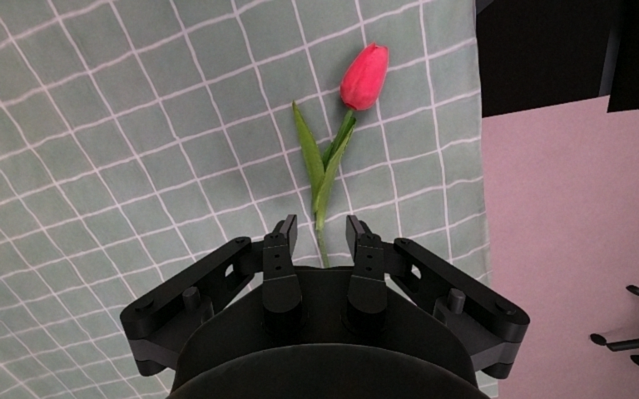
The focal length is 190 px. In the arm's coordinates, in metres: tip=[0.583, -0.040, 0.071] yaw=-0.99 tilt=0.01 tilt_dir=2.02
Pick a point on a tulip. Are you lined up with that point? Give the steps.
Tulip: pixel (364, 84)
Going straight down, the gripper lands at: (321, 215)
Gap right in the picture: about 0.029 m
Gap up in the picture: about 0.109 m
Picture right, in the arm's axes = (cos(yaw), sin(yaw)) = (cos(-0.99), sin(-0.99)) = (0.549, -0.836)
Picture up, in the arm's axes = (-sin(yaw), cos(yaw)) = (0.836, 0.549)
Move = gap right * picture right + gap up * picture up = 0.029 * (0.549, -0.836) + 0.109 * (0.836, 0.549) = (0.107, 0.036) m
Goal = tip + move = (0.583, -0.040) + (0.107, 0.036) = (0.690, -0.004) m
Length of the move = sqrt(0.107^2 + 0.036^2) = 0.113 m
Lined up (within 0.02 m)? 0.113 >= 0.02, so no
